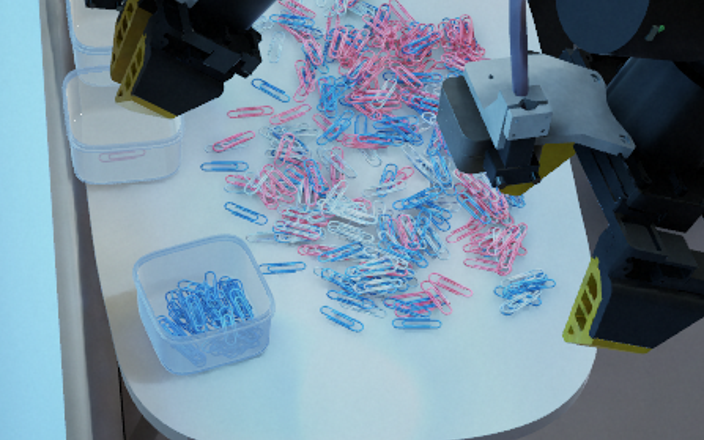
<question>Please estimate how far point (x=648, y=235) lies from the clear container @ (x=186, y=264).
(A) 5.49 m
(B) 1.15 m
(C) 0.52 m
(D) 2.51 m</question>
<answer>C</answer>
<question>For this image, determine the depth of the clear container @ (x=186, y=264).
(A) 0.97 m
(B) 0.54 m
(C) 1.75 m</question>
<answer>C</answer>
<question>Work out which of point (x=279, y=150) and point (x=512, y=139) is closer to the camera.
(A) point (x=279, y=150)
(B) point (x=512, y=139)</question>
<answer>B</answer>
